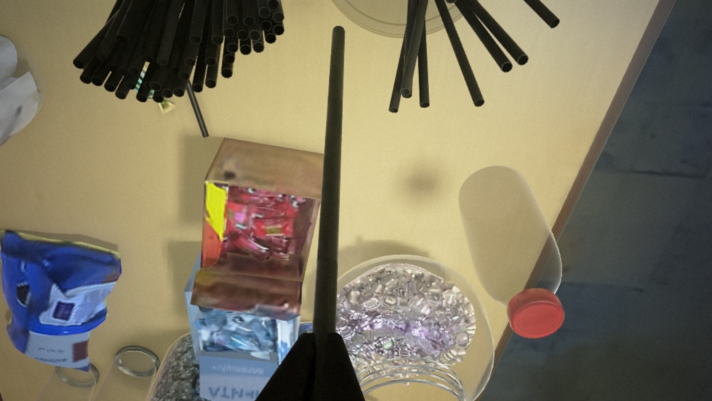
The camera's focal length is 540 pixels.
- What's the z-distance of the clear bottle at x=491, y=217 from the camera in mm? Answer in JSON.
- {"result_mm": 458}
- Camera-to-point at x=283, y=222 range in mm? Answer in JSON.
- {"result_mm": 505}
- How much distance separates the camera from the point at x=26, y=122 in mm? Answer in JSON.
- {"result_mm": 472}
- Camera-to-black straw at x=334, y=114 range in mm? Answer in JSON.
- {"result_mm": 197}
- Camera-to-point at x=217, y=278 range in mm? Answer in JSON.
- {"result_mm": 503}
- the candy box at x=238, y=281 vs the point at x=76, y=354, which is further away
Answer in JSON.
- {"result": "point at x=76, y=354"}
